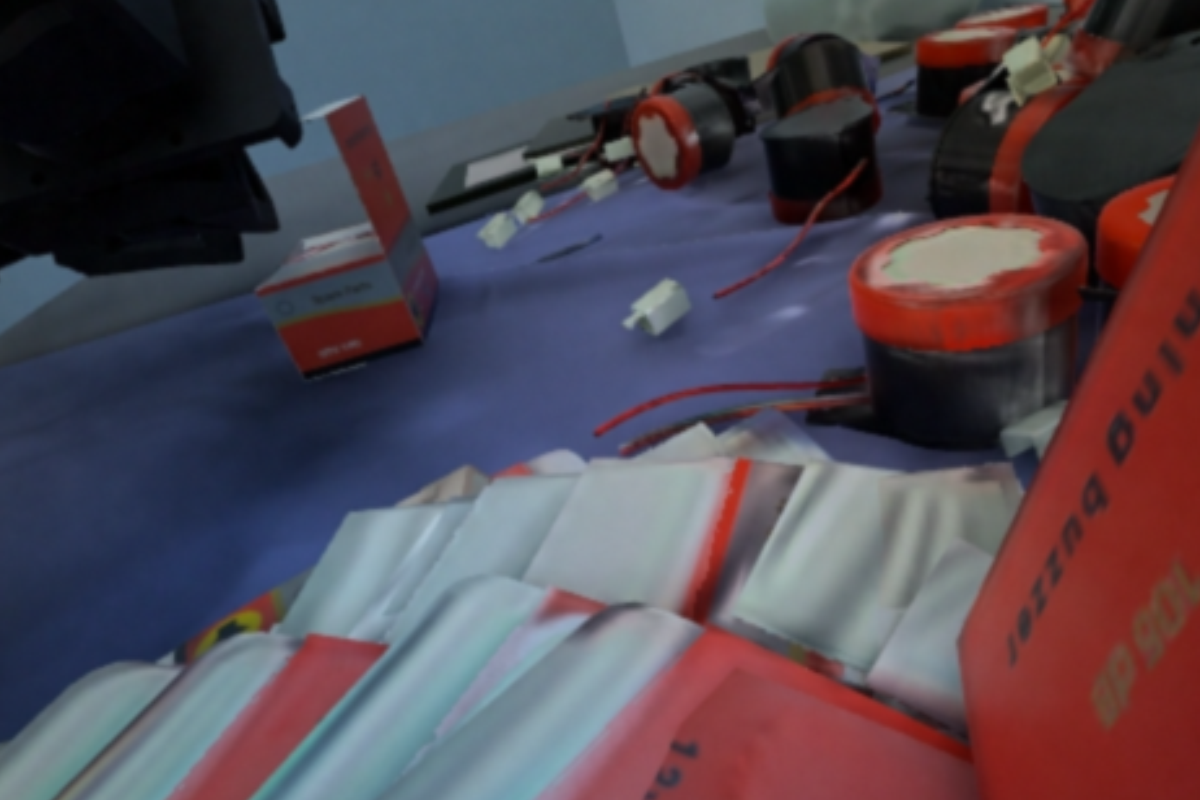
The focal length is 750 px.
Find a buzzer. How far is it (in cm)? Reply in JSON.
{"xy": [996, 362], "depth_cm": 16.3}
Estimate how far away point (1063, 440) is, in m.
0.066
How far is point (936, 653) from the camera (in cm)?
8.8
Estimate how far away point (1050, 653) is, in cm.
6.0
